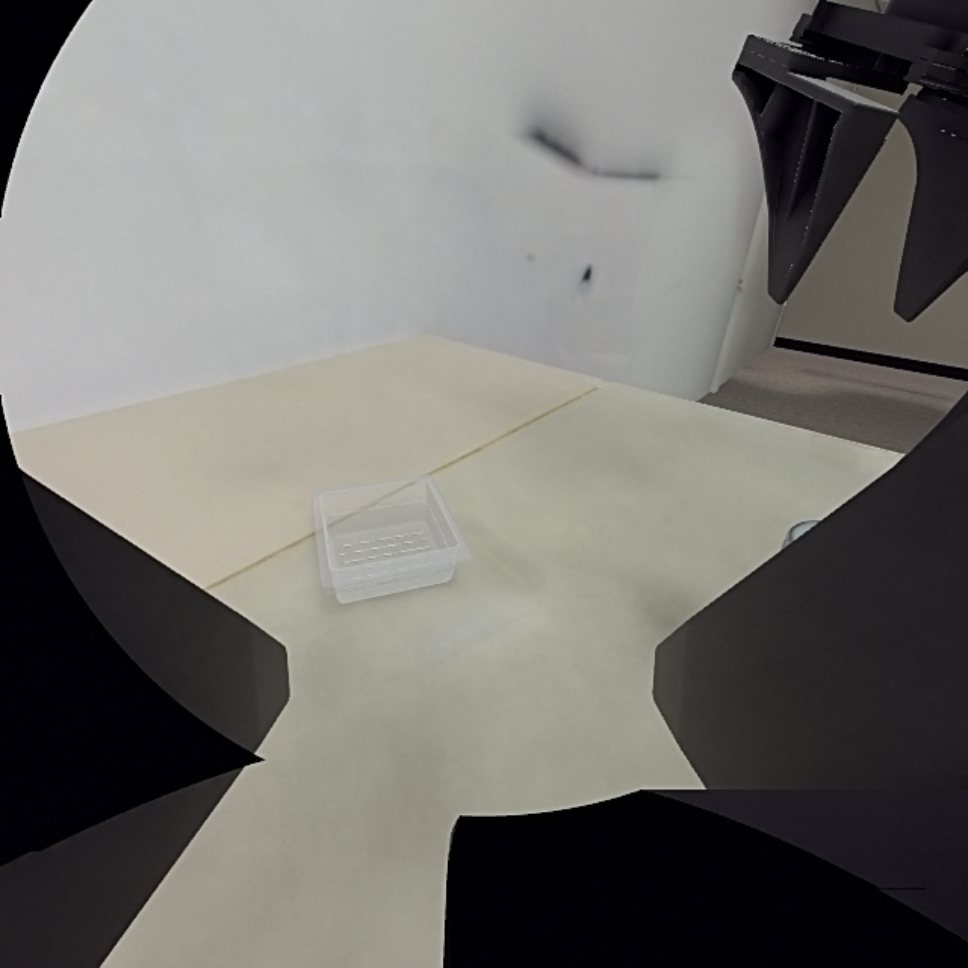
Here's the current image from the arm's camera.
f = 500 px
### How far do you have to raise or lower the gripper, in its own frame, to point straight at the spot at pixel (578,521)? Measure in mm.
56mm down

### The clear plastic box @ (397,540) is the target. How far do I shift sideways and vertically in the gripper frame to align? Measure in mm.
68mm to the left / 63mm down

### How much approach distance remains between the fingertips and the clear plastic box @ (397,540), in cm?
29.8cm

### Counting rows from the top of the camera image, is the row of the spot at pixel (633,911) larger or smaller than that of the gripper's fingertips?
Larger

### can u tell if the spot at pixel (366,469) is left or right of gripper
Left

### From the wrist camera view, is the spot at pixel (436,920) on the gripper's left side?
Yes

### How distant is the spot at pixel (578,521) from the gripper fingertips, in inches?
13.8in

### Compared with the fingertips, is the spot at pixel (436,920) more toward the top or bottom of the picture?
Bottom

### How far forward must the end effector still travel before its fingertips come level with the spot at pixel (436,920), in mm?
70mm

